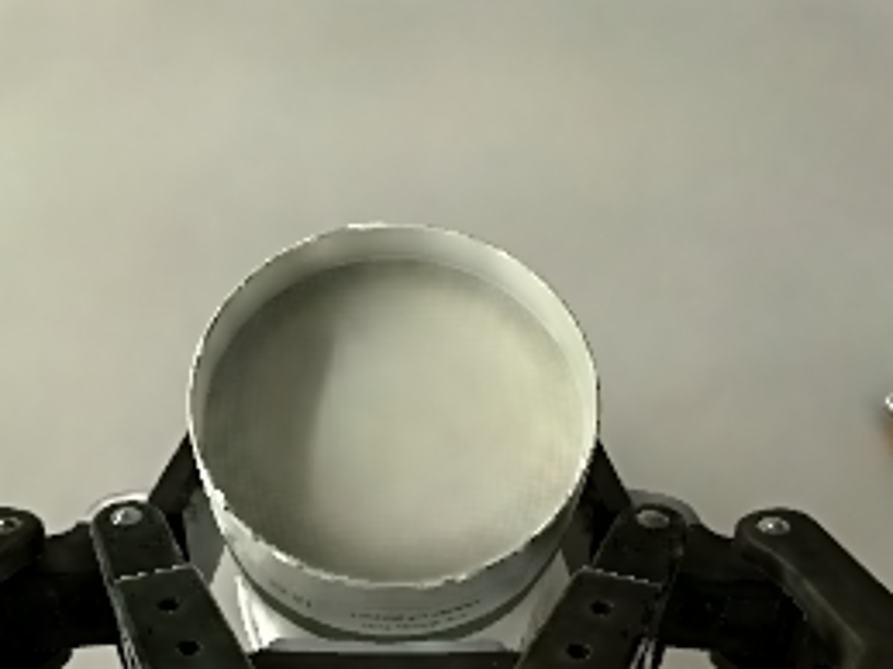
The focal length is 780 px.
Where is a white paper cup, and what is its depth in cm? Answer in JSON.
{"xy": [346, 518], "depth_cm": 10.9}
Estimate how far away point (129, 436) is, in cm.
22.2
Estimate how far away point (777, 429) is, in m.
0.223
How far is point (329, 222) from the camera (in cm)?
27.6
